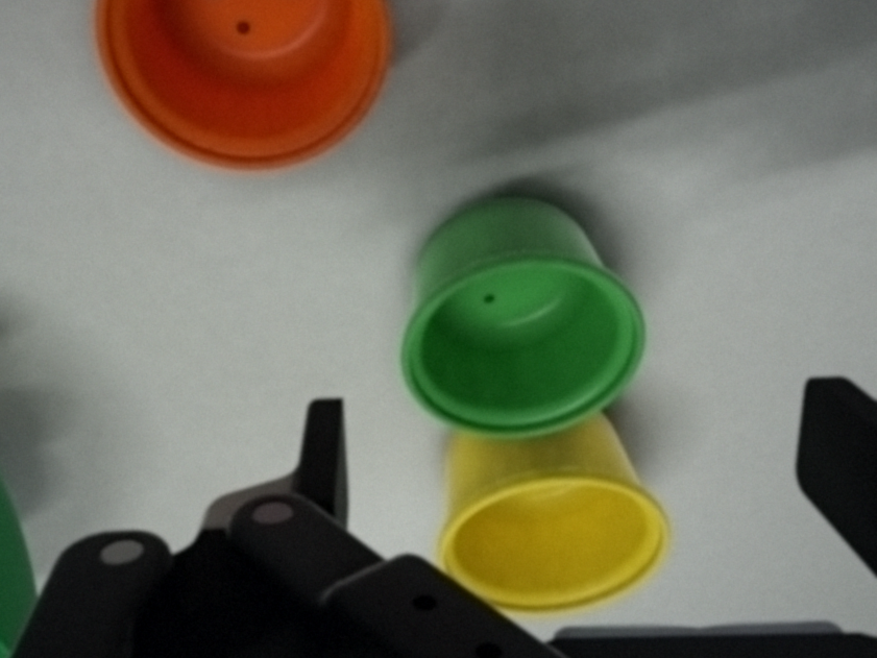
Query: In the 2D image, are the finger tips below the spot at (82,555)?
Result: no
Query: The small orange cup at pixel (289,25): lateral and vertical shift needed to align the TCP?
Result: 2.1 inches left; 2.7 inches up
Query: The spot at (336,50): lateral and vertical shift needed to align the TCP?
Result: 1.7 inches left; 2.5 inches up
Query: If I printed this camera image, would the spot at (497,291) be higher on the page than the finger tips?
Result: yes
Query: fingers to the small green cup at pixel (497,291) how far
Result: 2.8 inches
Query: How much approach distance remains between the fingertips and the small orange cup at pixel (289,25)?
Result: 1.7 inches
